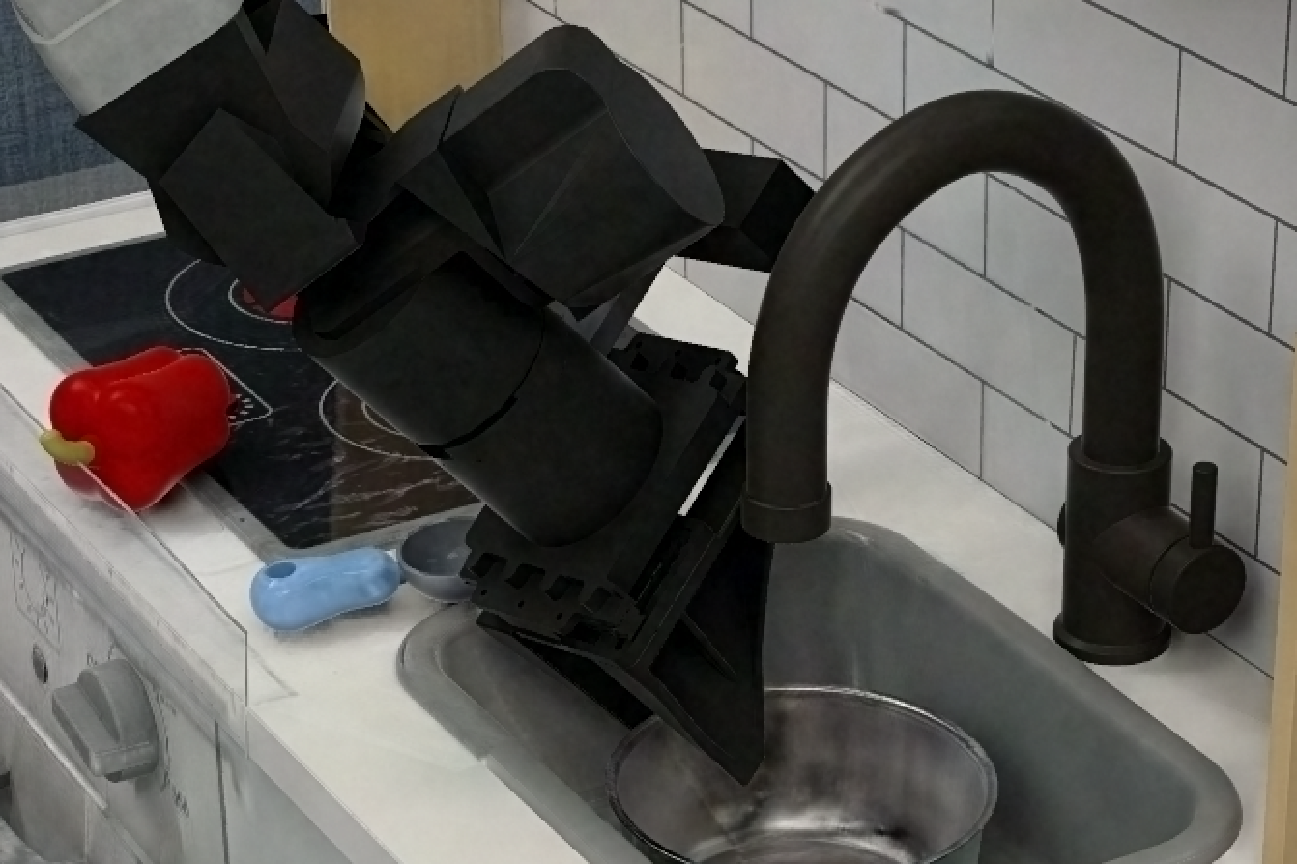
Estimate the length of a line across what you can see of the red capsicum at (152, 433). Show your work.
Actual size: about 4.6 cm
Edge pixels: (99, 367), (185, 475)
Apparent size = sqrt((185 - 99)^2 + (475 - 367)^2) = 138 px
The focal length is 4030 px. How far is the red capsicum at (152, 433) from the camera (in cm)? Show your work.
Distance = focal length * actual size / apparent size = 4030 * 4.6 / 138 = 134.3 cm
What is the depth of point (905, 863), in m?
1.262
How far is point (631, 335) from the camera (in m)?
1.461
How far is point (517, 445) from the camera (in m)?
1.175
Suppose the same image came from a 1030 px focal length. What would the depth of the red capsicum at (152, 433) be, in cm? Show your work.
Distance = focal length * actual size / apparent size = 1030 * 4.6 / 138 = 34.3 cm
